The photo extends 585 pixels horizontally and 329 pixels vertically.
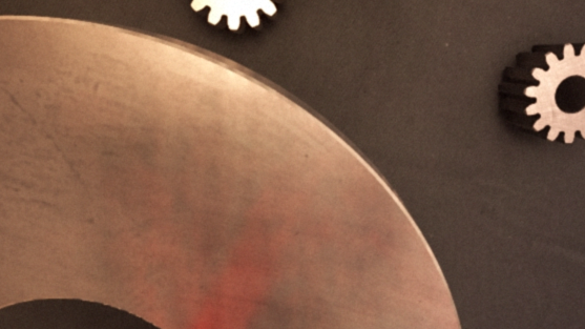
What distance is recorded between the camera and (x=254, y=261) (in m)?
0.072

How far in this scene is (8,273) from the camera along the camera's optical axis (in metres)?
0.075

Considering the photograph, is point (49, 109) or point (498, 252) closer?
point (49, 109)

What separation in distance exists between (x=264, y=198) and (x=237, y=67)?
20 millimetres

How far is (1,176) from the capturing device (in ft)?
0.230

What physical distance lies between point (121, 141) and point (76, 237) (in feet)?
0.057

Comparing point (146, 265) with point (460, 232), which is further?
point (460, 232)

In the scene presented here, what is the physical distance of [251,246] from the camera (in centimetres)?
7.2

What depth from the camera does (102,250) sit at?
0.073 meters

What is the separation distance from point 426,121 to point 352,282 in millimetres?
154

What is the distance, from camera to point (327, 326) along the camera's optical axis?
75 millimetres

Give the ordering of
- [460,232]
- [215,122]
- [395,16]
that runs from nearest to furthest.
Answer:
[215,122] < [395,16] < [460,232]

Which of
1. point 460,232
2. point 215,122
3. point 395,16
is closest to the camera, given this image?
point 215,122

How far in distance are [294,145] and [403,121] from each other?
0.507 ft

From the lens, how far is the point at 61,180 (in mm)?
70

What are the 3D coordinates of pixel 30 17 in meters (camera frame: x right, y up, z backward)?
(-0.035, 0.020, -0.064)

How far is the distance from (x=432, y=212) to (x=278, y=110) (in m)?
0.175

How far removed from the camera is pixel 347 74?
206 mm

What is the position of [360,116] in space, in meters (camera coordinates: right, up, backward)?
(0.032, 0.022, -0.211)

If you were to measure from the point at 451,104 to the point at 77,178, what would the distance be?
17.8 centimetres

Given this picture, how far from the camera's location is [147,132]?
6.7 cm

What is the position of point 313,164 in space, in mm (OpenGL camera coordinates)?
(3, 0, -68)

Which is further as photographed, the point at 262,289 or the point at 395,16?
the point at 395,16
